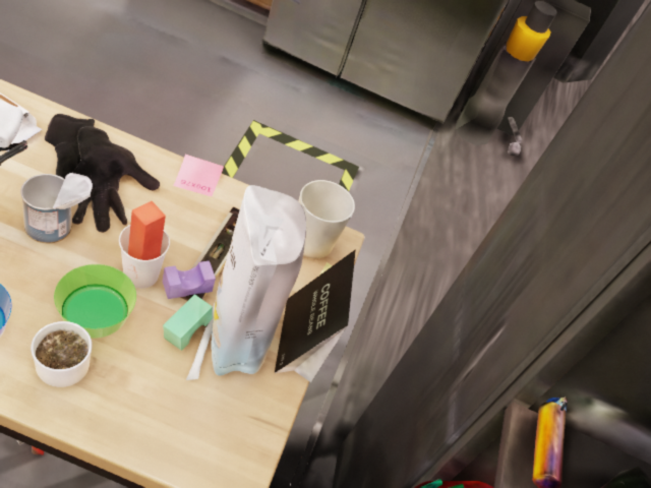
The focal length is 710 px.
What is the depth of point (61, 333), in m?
1.034
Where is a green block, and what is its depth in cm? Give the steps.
Position in the image: (181, 327)
Edges: (168, 341), (206, 303)
Size in pixels = √((206 - 168)² + (341 - 303)²) = 54 px
Real size ≈ 8.3 cm
Depth = focal length × real size / size in pixels = 710 × 8.3 / 54 = 109.1 cm
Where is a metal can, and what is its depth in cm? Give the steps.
Position in the image: (49, 199)
Edges: (55, 174), (58, 241)
Size in pixels = √((58 - 55)² + (241 - 174)²) = 67 px
Real size ≈ 11.1 cm
Depth = focal length × real size / size in pixels = 710 × 11.1 / 67 = 117.6 cm
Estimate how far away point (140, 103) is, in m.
2.925
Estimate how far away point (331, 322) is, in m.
1.078
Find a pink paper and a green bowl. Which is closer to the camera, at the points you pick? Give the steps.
Pink paper: at (196, 171), depth ≈ 135.5 cm
Green bowl: at (86, 289), depth ≈ 113.3 cm
Compare the depths: 113.3 < 135.5
Closer: green bowl
